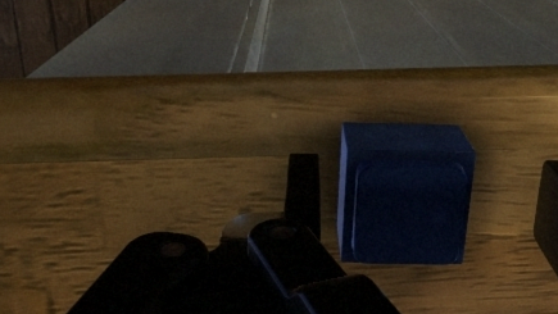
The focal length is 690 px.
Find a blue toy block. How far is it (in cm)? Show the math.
Position in the image: (393, 200)
Opposite edges: (404, 263), (408, 124)
Size in pixels = sqrt((408 - 404)^2 + (263 - 124)^2) = 139 px
True size: about 3.6 cm
Distance from the camera = focal length * true size / size in pixels = 690 * 3.6 / 139 = 17.9 cm
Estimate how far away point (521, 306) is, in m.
0.207
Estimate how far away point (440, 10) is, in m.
0.470
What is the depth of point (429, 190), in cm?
16.5
